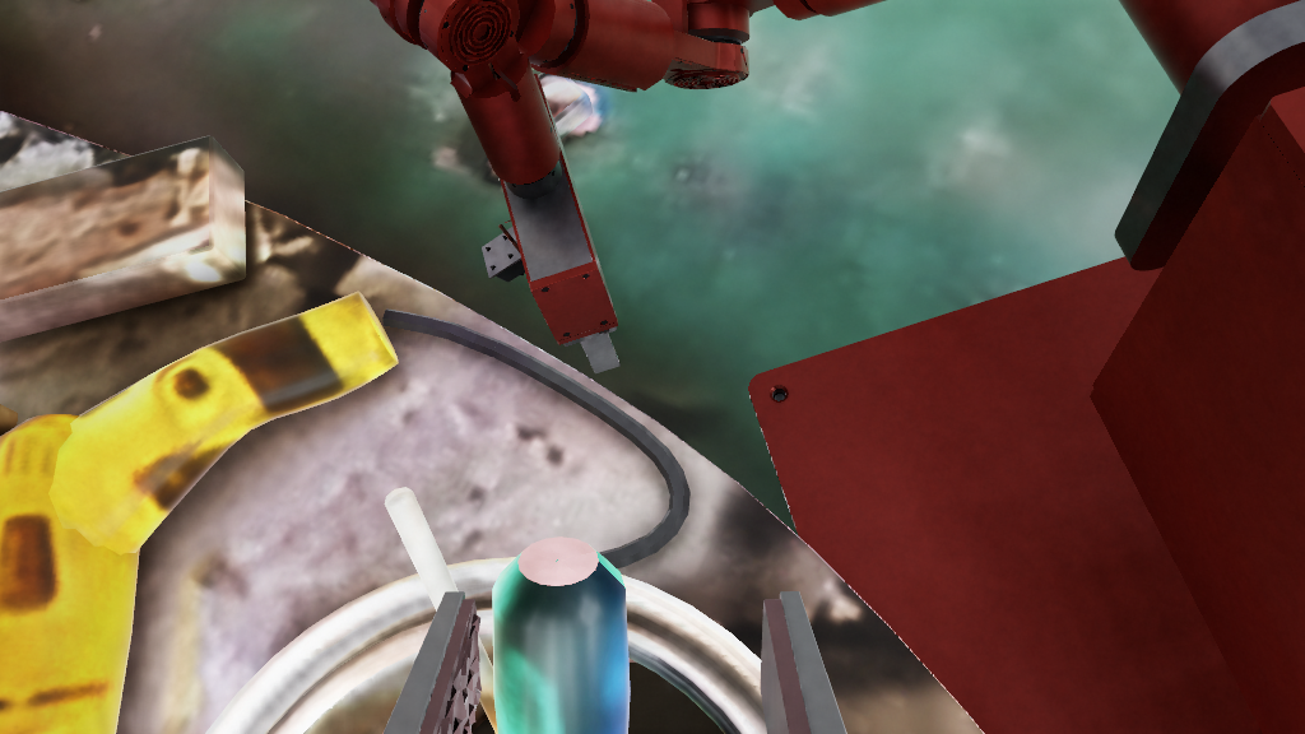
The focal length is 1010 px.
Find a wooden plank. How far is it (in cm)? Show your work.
Pixel: (86, 261)
Edge pixels: (98, 164), (135, 306)
Apparent span = sqrt((135 - 98)^2 + (306 - 164)^2) = 147 px
Physical span: about 6.9 cm
Distance = focal length * physical span / apparent span = 1010 * 6.9 / 147 = 47.4 cm
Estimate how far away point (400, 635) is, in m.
0.23
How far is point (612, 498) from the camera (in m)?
0.40
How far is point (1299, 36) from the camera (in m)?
0.32
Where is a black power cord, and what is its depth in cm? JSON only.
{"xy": [497, 352], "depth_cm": 42.4}
